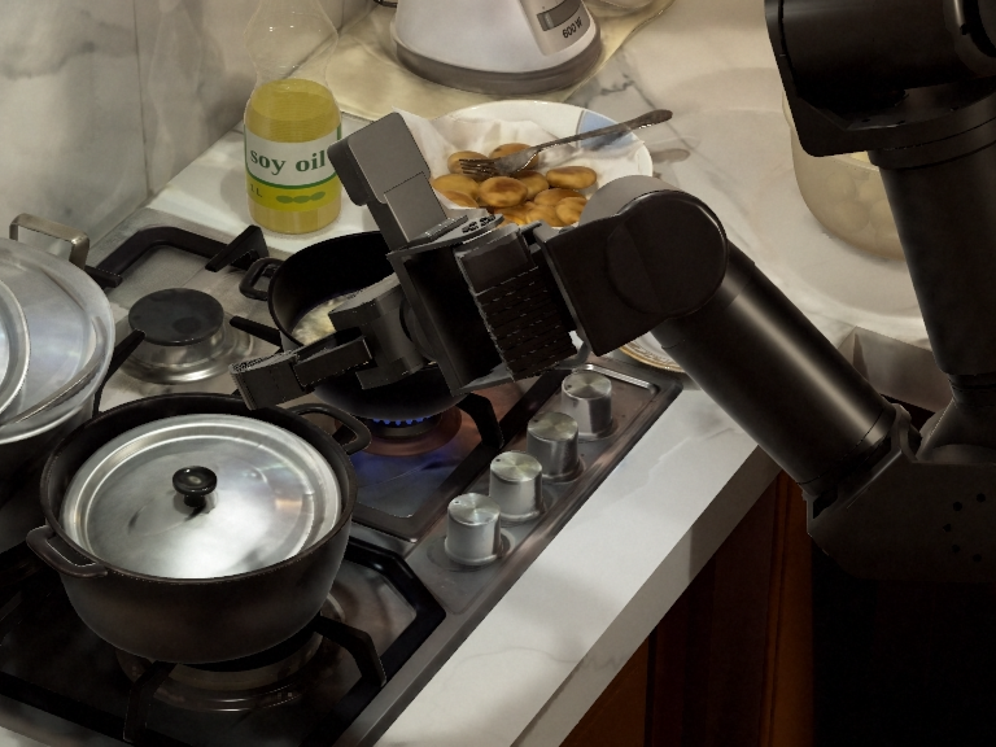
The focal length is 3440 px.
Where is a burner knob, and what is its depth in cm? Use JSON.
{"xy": [468, 540], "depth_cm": 247.5}
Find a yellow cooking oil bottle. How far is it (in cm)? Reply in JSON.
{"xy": [274, 131], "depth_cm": 276.5}
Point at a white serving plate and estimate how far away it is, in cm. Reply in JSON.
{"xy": [553, 122], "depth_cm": 292.7}
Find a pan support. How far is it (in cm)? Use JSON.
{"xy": [344, 713], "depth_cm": 234.4}
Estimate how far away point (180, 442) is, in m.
2.41
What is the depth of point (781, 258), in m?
2.83
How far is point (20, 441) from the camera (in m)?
2.35
